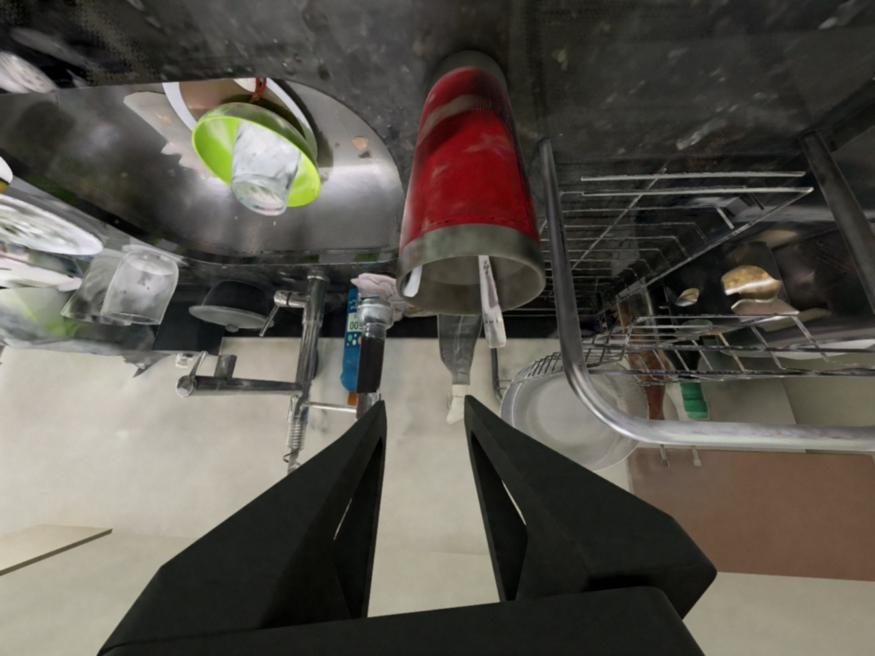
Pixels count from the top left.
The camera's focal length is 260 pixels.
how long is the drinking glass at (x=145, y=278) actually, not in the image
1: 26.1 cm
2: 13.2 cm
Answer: 2
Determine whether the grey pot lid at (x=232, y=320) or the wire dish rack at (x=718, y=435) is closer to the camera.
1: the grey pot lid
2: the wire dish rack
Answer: 2
